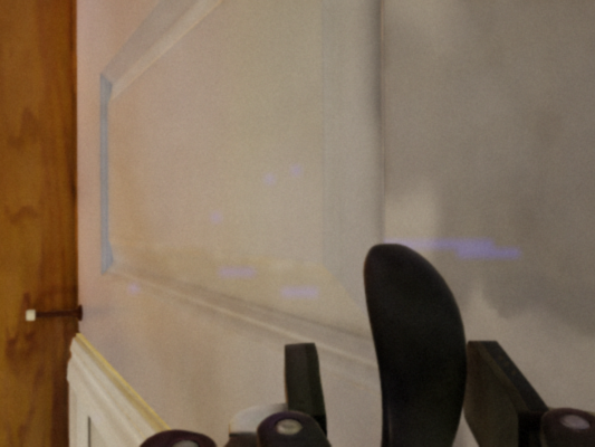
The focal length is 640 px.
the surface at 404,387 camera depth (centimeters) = 14.5
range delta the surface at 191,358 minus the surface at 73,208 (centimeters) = -52.7
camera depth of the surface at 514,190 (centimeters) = 19.0
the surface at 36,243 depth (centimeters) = 97.1
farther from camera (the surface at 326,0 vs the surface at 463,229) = surface at 326,0
